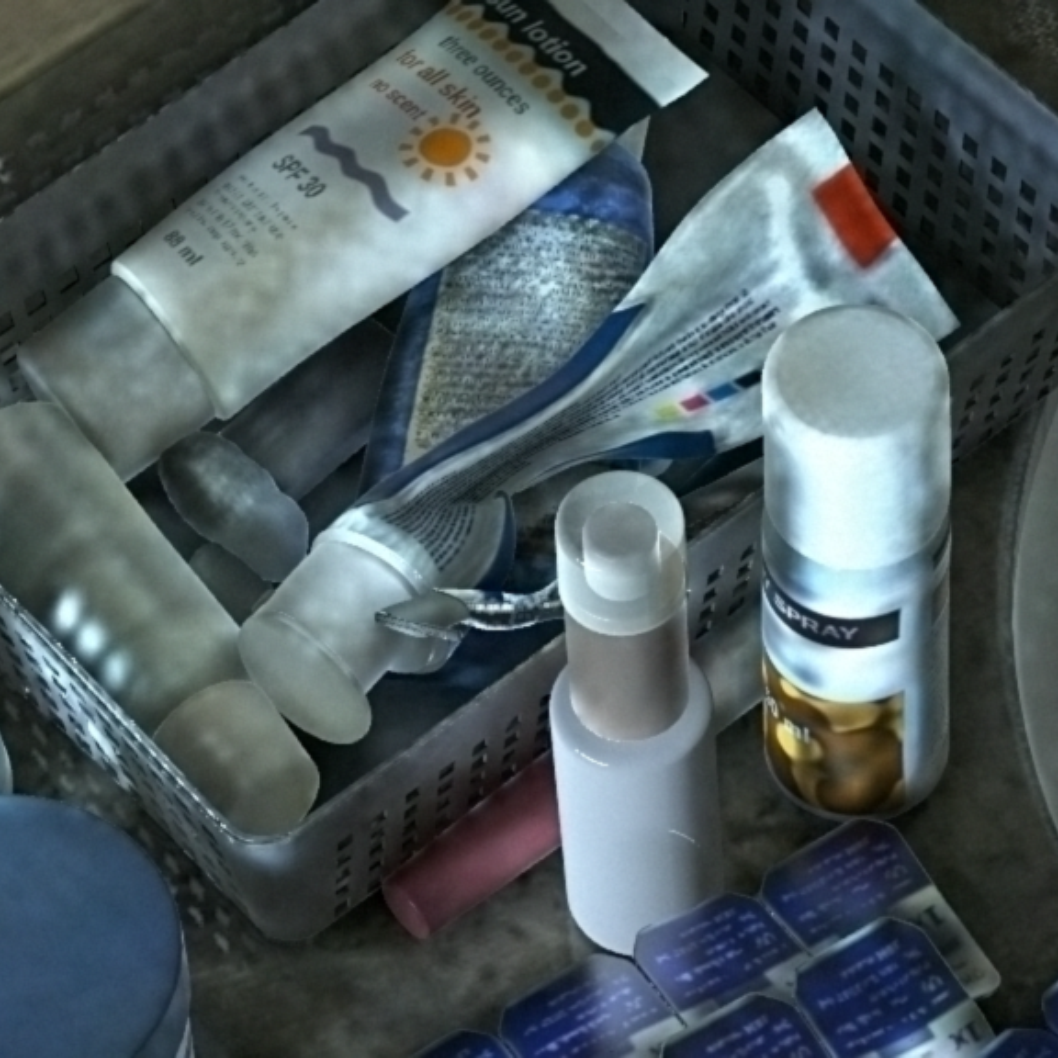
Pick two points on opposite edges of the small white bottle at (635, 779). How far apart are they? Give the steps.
Actual size ≈ 3.0 cm
Edges: (556, 784), (717, 774)
Size in the image = √((717 − 556)² + (784 − 774)²) = 161 px
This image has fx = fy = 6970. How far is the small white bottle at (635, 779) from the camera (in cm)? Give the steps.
Depth = focal length × actual size / size in the image = 6970 × 3.0 / 161 = 129.9 cm
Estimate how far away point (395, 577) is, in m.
1.331
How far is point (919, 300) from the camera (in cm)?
138.3
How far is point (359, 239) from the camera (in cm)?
137.5
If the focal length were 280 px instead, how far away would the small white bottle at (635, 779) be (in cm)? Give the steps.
Depth = focal length × actual size / size in the image = 280 × 3.0 / 161 = 5.2 cm
